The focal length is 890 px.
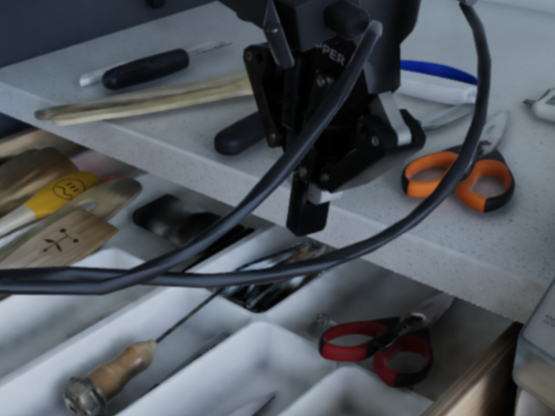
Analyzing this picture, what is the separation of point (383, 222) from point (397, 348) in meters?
0.109

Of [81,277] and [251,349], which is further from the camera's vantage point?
[251,349]

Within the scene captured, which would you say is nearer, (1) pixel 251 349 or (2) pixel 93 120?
(1) pixel 251 349

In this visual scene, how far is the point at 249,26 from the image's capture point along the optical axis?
3.760 feet

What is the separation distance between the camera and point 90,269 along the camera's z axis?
0.253 metres

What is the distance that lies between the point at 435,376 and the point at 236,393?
17.1 centimetres

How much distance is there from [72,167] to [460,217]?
46.1cm

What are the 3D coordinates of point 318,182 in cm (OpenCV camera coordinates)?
(2.2, -1.4, 47.8)

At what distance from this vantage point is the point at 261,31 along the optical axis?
1127mm

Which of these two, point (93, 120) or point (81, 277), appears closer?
point (81, 277)

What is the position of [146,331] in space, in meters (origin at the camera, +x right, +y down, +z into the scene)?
(-0.118, 0.111, 0.796)

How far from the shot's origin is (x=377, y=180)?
0.762m

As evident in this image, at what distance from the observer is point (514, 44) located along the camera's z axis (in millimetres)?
1082

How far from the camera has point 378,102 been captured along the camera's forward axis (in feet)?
1.413

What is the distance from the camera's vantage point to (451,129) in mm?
856

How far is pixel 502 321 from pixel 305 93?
1.473 feet

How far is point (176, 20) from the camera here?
1169mm
